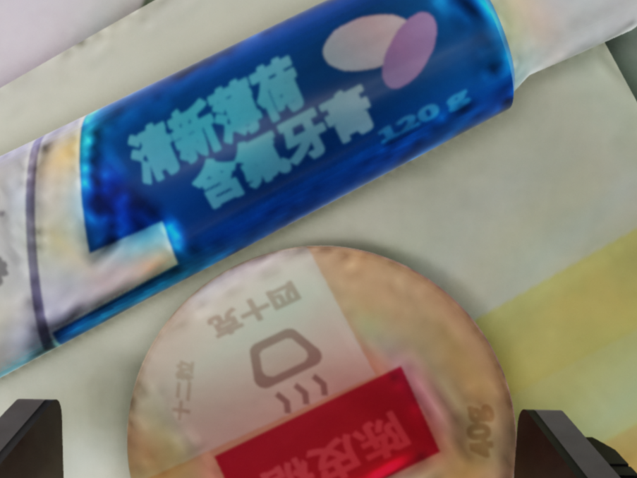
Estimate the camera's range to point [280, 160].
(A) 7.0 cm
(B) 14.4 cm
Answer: (B)
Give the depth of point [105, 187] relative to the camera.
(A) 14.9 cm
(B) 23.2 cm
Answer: (A)
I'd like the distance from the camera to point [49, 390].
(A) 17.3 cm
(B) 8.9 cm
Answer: (A)
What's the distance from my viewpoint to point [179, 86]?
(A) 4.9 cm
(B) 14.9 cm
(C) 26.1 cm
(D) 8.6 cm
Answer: (B)
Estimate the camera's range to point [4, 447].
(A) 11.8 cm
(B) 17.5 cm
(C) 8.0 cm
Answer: (A)
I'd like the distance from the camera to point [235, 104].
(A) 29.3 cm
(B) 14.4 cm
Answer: (B)
